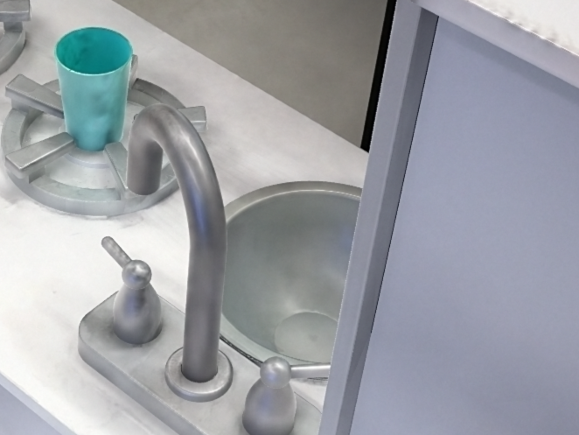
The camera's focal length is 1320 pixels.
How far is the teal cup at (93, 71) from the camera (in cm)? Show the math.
Physical span ≈ 7.9 cm
Edges: (93, 27), (93, 151)
Span in the image = 151 − 27 = 124 px
Depth = focal length × physical span ÷ span in the image = 1320 × 7.9 ÷ 124 = 84.1 cm
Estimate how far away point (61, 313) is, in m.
0.791
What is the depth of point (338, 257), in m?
0.880
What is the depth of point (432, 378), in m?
0.503
